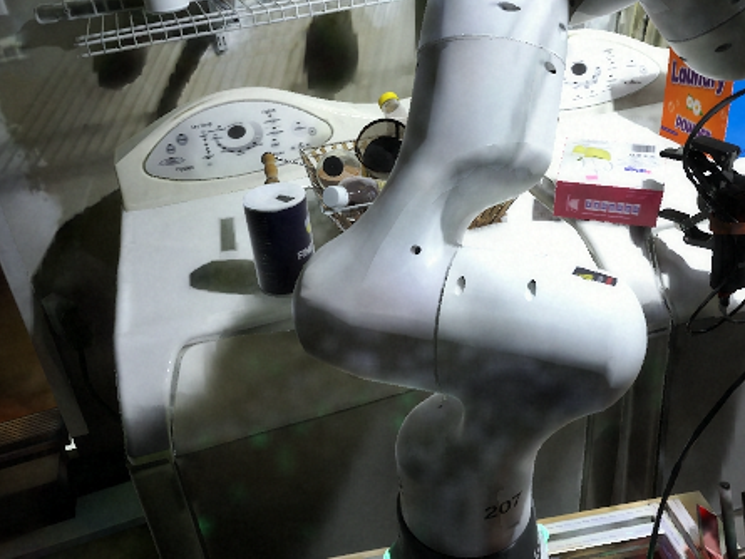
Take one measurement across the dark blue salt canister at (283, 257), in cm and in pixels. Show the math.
Physical size ≈ 15.7 cm
Endpoints: (272, 184), (289, 297)
Size in pixels = √((289 - 272)² + (297 - 184)²) = 114 px
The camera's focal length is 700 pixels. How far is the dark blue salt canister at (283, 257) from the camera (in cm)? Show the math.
Depth = focal length × physical size / size in pixels = 700 × 15.7 / 114 = 96.4 cm
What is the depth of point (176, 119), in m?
1.284
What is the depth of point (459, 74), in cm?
47.8
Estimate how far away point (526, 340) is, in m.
0.438
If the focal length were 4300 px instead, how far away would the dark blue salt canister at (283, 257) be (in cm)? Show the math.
Depth = focal length × physical size / size in pixels = 4300 × 15.7 / 114 = 592.2 cm
